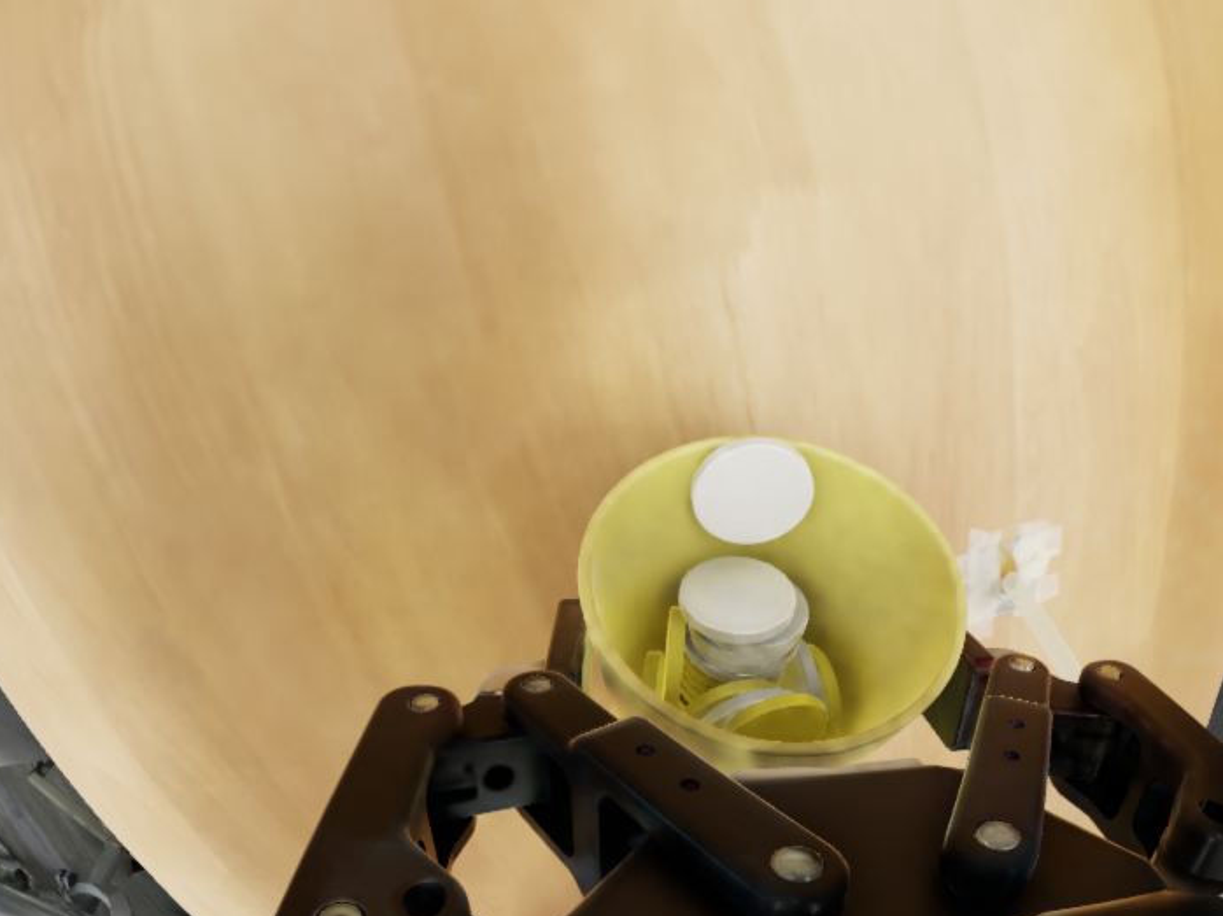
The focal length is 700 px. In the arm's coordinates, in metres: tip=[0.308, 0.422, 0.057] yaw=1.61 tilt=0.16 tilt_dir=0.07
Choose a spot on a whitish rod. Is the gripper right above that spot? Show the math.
Whitish rod: pixel (1048, 631)
Where the gripper would land: (740, 610)
Error right in the image ≈ 0.108 m
Error up in the image ≈ -0.021 m
Image right, in the arm's axes = (cos(yaw), sin(yaw)) = (cos(1.61), sin(1.61)) = (-0.039, 0.999)
Image up, in the arm's axes = (-sin(yaw), cos(yaw)) = (-0.999, -0.039)
Move = error right · image right + error up · image up = 0.108 · (-0.039, 0.999) + (-0.021) · (-0.999, -0.039) = (0.017, 0.109) m
Goal = tip + move = (0.308, 0.422) + (0.017, 0.109) = (0.325, 0.531) m
Distance to move = √(0.017² + 0.109²) = 0.110 m
Lined up (within 0.02 m)? 0.110 ≥ 0.02, so no
